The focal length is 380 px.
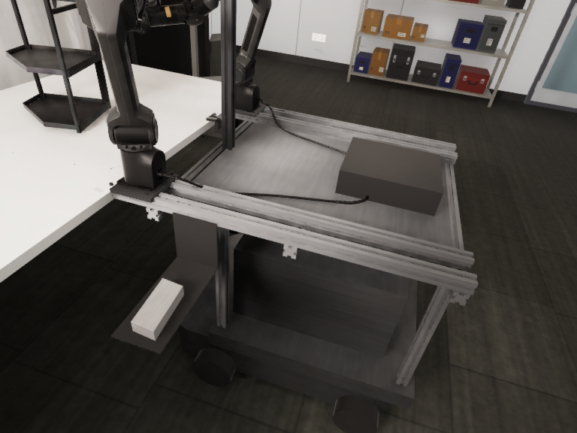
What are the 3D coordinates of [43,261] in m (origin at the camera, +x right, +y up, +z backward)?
(-1.109, -0.202, -1.696)

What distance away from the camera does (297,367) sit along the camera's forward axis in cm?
115.2

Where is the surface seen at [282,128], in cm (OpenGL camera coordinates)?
(-1.9, 30.2, -129.4)

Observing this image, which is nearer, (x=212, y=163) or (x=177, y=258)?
(x=177, y=258)

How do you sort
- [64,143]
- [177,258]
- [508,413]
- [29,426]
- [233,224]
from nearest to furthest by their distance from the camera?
[233,224], [177,258], [64,143], [29,426], [508,413]

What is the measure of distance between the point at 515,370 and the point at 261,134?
52.15 inches

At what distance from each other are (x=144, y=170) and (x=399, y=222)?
2.021 feet

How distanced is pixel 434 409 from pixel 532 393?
0.404 m

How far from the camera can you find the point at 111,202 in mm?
2100

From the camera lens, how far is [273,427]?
1.208 m

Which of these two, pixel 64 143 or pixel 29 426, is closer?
pixel 64 143

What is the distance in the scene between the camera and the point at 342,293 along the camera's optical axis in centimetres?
106.4

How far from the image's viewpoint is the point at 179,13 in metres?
1.223

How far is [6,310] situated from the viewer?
1467 millimetres

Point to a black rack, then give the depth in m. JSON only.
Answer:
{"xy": [85, 110], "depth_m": 1.209}

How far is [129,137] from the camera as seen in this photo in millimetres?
819

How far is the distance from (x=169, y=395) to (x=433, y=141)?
1.245 metres

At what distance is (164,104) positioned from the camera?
1.356 metres
